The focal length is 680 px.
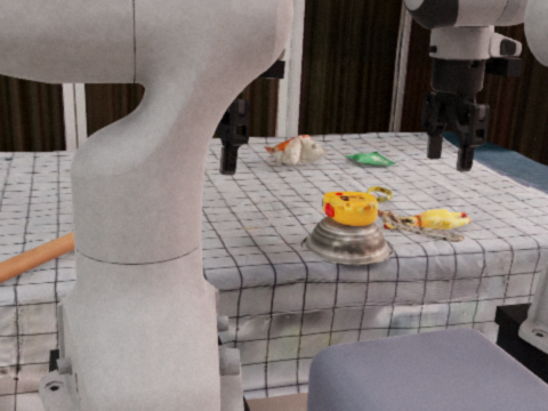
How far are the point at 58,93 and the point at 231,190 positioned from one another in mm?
515

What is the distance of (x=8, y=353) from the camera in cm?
82.3

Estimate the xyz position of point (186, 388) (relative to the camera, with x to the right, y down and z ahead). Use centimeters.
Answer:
(-6.6, 13.9, 51.8)

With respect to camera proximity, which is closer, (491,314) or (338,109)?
(491,314)

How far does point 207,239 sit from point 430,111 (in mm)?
418

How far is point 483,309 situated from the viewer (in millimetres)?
1057

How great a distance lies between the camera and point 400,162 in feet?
4.906

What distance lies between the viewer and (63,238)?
0.937 m

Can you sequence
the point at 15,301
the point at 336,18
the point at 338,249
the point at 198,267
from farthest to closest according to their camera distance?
the point at 336,18 > the point at 338,249 > the point at 15,301 > the point at 198,267

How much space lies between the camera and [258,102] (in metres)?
1.681

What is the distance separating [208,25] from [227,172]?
447 millimetres

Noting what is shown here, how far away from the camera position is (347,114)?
186.2 cm

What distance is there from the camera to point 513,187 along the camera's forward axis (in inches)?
52.05

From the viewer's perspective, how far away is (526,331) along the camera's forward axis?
0.744 metres

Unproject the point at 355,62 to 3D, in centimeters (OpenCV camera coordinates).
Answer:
(21.6, -38.1, 183.1)

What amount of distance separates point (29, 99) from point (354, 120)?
2.837 feet

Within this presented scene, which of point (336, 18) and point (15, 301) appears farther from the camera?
point (336, 18)
